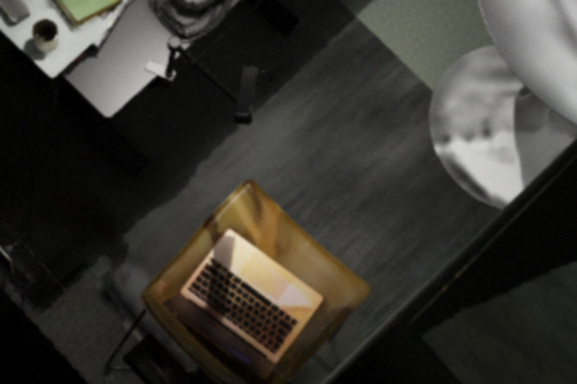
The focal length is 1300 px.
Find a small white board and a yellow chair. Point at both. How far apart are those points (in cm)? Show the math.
Small white board: at (54, 62), depth ≈ 323.4 cm
Yellow chair: at (271, 228), depth ≈ 339.7 cm
Gap in the image plane ≈ 69.0 cm
Depth gap = 339.7 - 323.4 = 16.3 cm
Total distance = √(gap in the image plane² + depth gap²) = √(69.0² + 16.3²) = 70.9 cm
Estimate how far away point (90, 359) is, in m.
3.944
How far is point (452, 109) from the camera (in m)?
4.392
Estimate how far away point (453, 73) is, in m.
4.451
